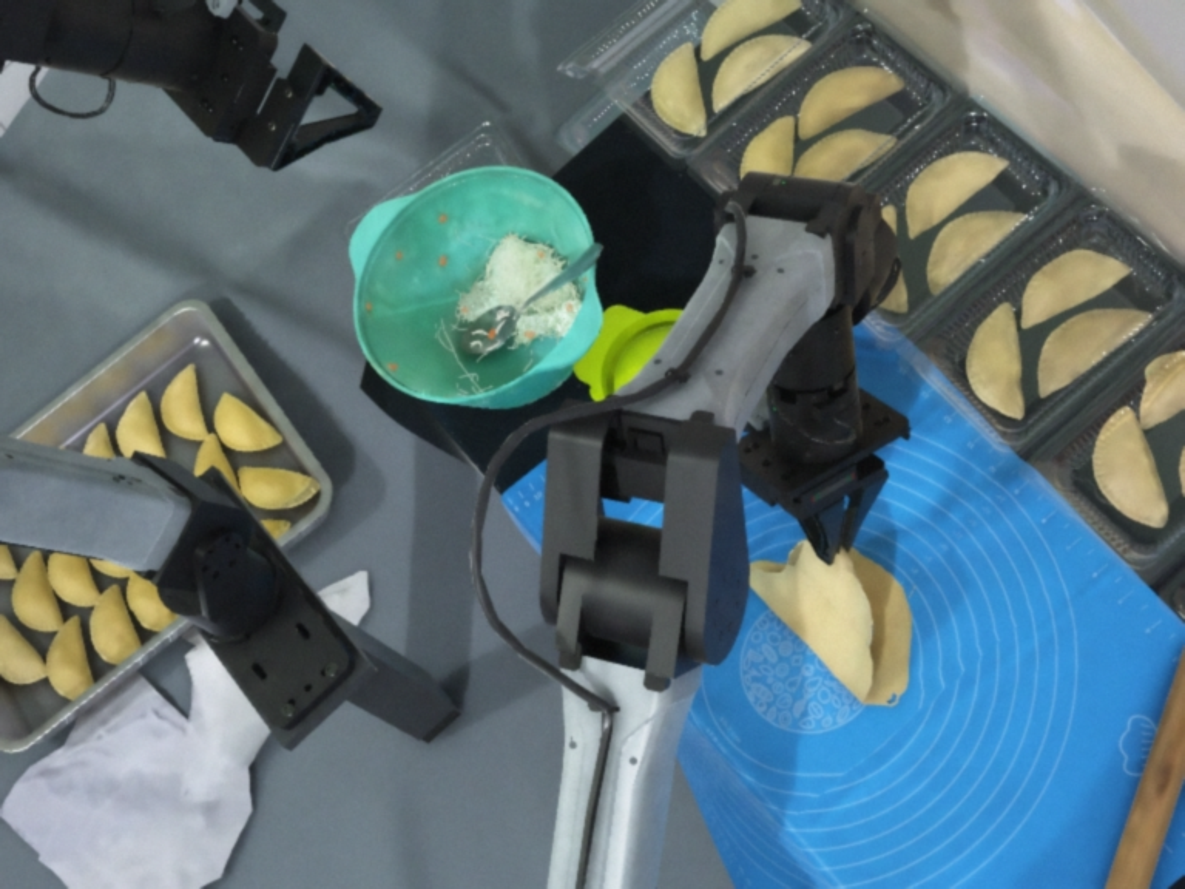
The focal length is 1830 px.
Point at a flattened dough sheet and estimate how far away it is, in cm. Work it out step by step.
Pixel: (869, 638)
Endpoints: (791, 551), (908, 671)
Size in the image = sqrt((908 - 791)^2 + (671 - 551)^2) = 168 px
Real size: about 11.3 cm
Depth = focal length * real size / size in the image = 1830 * 11.3 / 168 = 123.1 cm
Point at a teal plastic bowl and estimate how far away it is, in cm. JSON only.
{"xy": [465, 221], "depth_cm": 140.7}
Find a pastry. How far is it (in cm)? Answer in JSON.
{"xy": [176, 397], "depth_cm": 175.5}
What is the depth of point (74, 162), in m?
1.936
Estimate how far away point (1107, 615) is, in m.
1.207
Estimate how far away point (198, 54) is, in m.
0.948
